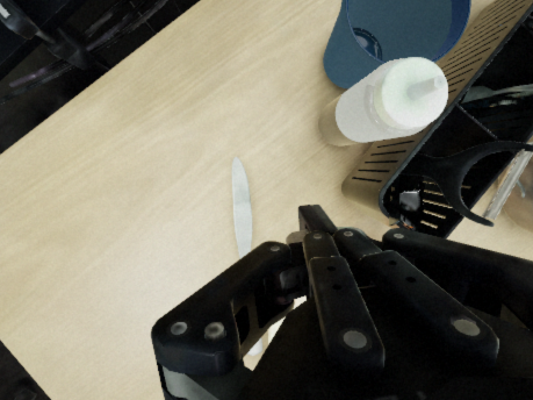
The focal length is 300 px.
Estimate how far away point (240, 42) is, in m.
0.319
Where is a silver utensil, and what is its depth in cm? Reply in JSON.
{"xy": [246, 222], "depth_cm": 33.0}
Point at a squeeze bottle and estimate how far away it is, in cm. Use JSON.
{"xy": [352, 105], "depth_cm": 21.0}
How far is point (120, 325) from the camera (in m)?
0.339
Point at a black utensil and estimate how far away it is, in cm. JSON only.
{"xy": [459, 163], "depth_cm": 23.0}
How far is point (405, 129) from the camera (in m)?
0.186
